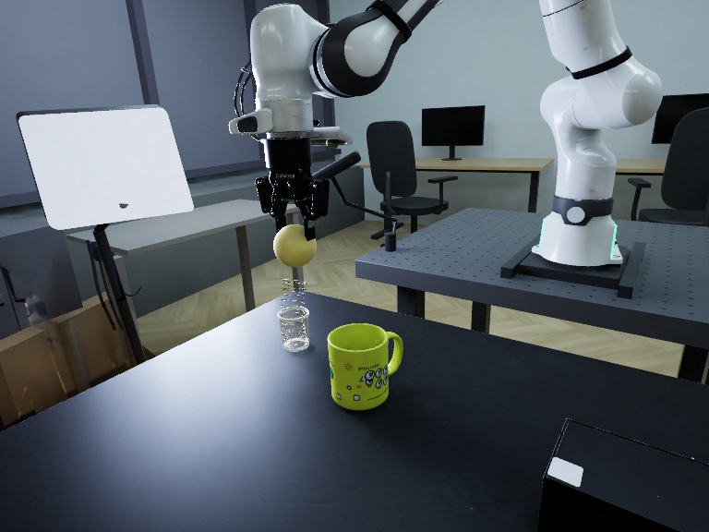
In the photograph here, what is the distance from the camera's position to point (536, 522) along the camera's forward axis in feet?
1.423

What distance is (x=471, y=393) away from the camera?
0.639 metres

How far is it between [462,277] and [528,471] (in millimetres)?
546

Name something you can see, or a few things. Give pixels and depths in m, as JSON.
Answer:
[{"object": "yellow green mug", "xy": [354, 352], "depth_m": 0.580}, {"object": "pale yellow ball", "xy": [285, 245], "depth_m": 0.721}, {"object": "clear cylindrical container", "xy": [294, 341], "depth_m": 0.769}]

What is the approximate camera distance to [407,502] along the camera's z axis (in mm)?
462

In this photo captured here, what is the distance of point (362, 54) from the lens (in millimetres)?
580

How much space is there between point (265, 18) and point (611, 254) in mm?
817

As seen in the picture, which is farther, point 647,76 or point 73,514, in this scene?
point 647,76

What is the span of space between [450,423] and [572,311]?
439mm

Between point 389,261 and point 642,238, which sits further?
point 642,238

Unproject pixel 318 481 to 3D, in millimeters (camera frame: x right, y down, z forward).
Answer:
(-40, 245, 494)

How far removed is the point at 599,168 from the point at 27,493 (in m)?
1.053

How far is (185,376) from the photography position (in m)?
0.716

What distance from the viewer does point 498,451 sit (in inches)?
20.78

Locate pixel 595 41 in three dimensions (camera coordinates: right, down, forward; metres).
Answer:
(0.438, -0.407, 0.787)

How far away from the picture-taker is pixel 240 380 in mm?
699

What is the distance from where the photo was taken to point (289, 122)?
655mm

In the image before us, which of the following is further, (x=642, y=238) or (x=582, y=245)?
(x=642, y=238)
